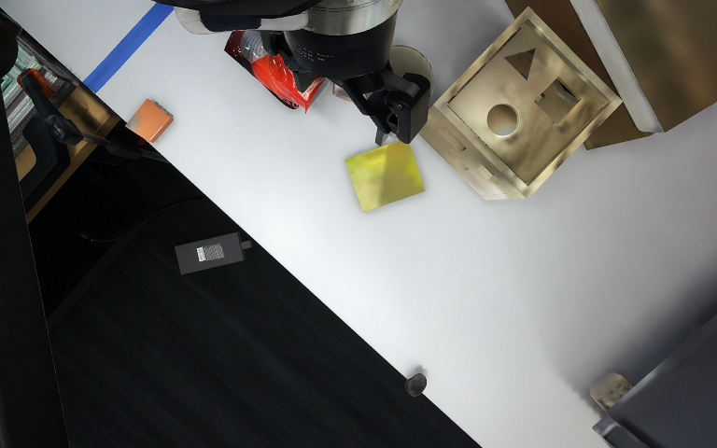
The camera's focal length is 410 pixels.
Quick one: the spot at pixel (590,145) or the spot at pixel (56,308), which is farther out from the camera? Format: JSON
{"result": "spot at pixel (56,308)"}
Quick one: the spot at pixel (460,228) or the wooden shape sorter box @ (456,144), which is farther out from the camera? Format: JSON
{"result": "spot at pixel (460,228)"}
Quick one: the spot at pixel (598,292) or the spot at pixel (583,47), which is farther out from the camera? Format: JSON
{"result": "spot at pixel (598,292)"}
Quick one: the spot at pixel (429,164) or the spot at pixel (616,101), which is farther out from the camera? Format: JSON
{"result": "spot at pixel (429,164)"}
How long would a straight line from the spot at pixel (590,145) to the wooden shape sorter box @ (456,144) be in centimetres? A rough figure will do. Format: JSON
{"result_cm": 21}
